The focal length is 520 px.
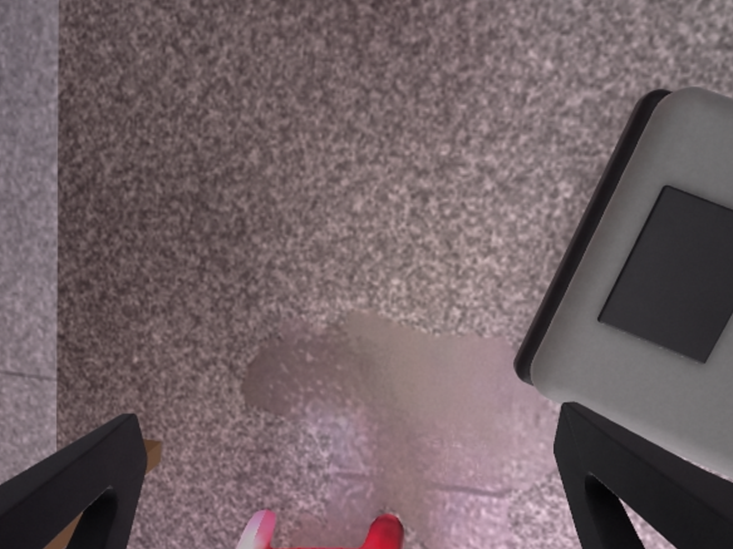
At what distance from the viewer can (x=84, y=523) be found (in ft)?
0.313

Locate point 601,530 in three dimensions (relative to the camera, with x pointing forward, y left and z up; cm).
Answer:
(9.6, -4.3, -4.7)

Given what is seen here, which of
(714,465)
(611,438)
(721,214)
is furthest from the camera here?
(714,465)

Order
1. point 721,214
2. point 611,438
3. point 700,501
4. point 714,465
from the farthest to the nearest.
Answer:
1. point 714,465
2. point 721,214
3. point 611,438
4. point 700,501

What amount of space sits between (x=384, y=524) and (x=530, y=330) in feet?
1.529

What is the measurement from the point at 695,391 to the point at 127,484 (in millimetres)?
797

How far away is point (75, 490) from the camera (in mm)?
84

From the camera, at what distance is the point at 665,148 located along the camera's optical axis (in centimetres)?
69.2

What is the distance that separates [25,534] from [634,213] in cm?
76.2

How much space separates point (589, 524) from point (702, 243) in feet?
2.341

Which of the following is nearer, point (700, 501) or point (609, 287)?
point (700, 501)

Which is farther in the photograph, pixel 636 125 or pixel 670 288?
pixel 636 125

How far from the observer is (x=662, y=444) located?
2.436 feet

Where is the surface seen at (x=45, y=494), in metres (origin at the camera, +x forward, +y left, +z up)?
(0.076, 0.048, -0.033)

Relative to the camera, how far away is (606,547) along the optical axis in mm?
94

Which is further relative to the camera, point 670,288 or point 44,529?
point 670,288

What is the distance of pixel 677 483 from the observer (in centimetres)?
7.4

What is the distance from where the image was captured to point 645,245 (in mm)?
697

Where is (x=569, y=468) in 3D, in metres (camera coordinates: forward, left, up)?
(0.108, -0.042, -0.040)

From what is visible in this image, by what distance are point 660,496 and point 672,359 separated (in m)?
0.743

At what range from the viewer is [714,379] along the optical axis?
2.335 feet

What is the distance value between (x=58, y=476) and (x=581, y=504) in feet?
0.306

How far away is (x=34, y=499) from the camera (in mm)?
74
